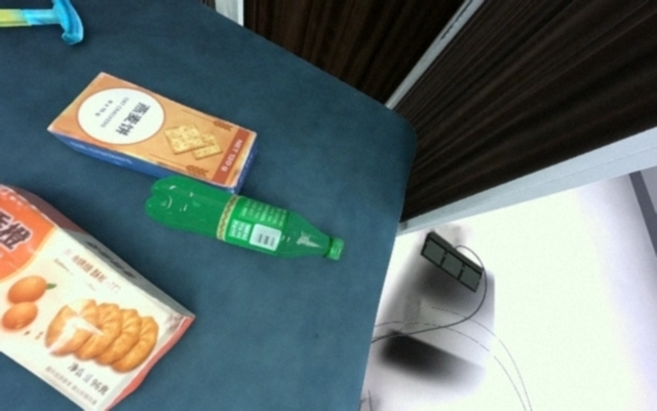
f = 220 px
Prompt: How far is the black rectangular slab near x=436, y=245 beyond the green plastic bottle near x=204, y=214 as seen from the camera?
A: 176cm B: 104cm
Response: B

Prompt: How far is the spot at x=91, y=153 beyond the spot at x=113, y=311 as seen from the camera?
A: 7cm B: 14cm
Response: A

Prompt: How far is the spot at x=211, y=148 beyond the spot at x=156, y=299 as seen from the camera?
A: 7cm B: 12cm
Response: A

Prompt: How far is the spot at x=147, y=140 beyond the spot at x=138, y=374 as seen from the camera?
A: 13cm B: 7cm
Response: B

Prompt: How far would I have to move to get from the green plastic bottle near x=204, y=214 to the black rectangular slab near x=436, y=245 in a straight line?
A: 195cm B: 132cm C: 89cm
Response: B

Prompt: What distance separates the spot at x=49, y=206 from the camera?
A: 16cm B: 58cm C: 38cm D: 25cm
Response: D

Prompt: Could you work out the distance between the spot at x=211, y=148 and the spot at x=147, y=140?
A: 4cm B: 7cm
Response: B

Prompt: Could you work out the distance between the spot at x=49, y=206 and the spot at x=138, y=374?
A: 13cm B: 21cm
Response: B

